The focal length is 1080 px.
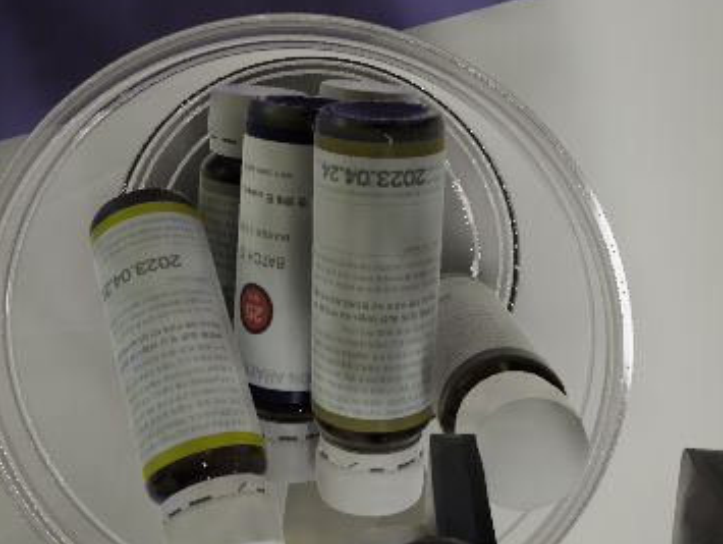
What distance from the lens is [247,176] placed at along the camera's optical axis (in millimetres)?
211

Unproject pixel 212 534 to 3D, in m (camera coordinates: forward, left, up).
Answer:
(0.193, 0.027, -0.047)

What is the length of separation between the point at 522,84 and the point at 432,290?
0.228 ft

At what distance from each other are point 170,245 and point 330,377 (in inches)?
1.76

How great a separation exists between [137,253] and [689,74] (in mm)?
130

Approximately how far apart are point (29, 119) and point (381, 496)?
118 millimetres

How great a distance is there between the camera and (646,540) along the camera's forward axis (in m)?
0.28

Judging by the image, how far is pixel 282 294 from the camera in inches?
8.32

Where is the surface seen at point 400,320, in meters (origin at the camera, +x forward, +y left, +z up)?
(0.196, -0.007, -0.009)

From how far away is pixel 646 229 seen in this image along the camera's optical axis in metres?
0.25

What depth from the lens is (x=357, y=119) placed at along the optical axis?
0.610ft

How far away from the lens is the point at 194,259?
220mm

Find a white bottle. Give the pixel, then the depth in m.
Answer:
[194, 363], 0.206 m

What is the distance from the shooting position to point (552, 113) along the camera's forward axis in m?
0.25

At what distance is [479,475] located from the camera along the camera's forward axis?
0.484 feet
